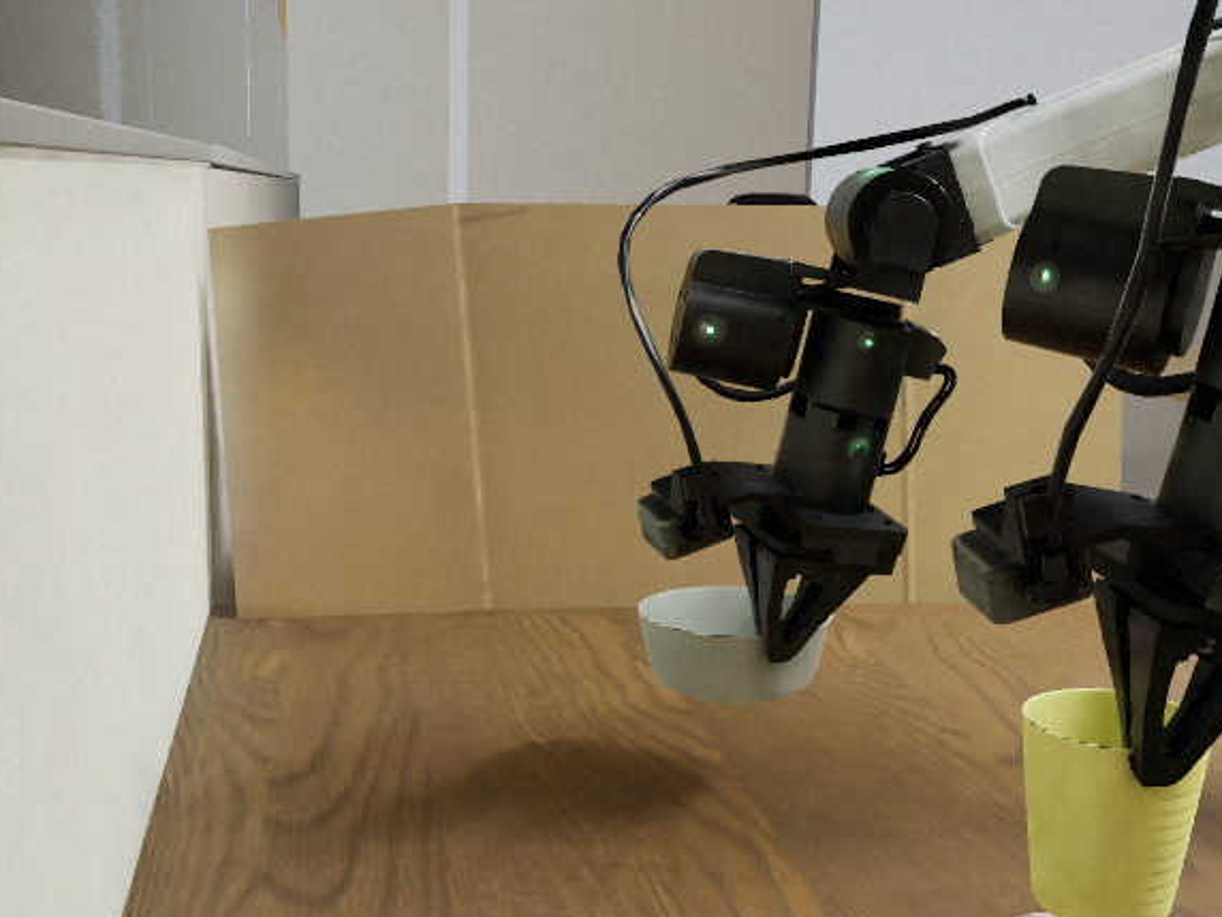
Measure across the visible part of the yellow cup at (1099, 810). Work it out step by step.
Physical size ≈ 6.6 cm
Opposite edges: (1027, 810), (1196, 810)
Size in pixels = 1196 - 1027 = 169 px
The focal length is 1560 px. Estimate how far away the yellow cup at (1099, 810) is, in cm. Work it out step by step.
Distance from the camera = focal length × physical size / size in pixels = 1560 × 6.6 / 169 = 60.9 cm
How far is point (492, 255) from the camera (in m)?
1.326
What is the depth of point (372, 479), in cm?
132.1
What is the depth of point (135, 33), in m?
1.150
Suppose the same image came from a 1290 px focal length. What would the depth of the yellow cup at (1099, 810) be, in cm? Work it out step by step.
Distance from the camera = focal length × physical size / size in pixels = 1290 × 6.6 / 169 = 50.4 cm
